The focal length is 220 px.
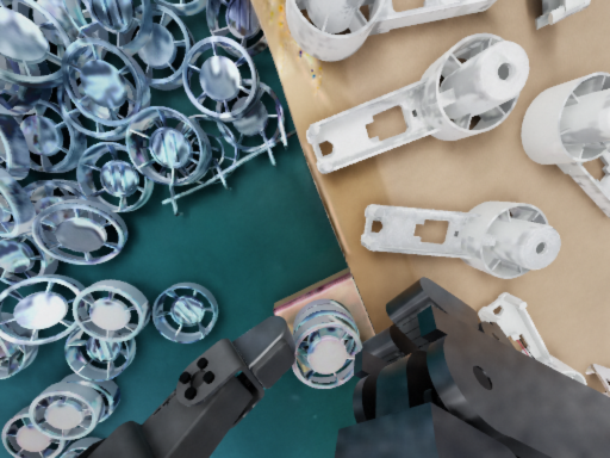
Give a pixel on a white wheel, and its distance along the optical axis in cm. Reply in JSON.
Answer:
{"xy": [325, 356], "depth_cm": 11.8}

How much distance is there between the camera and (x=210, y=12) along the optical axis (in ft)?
0.398

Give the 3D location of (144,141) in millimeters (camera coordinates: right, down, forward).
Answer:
(-93, -51, 129)

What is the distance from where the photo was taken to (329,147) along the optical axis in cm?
11.0

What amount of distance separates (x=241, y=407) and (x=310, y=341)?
0.046 metres

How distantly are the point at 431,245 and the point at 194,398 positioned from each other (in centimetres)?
12.6

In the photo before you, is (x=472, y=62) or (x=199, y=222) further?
(x=199, y=222)

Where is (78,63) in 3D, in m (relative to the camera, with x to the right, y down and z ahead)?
(-0.122, -0.089, 0.120)

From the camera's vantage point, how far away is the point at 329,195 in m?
0.115

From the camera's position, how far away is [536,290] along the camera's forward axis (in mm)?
138

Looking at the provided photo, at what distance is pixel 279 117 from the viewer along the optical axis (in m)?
0.129

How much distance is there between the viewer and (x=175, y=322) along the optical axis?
152 mm

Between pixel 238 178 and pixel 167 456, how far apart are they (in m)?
0.126

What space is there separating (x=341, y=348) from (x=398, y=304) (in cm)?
4.1

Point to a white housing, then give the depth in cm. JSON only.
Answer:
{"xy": [481, 239], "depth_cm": 10.8}

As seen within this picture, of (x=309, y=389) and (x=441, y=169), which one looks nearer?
(x=441, y=169)

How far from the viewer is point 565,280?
14.0cm

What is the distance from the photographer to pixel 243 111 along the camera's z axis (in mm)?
121

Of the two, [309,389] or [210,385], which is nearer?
[210,385]
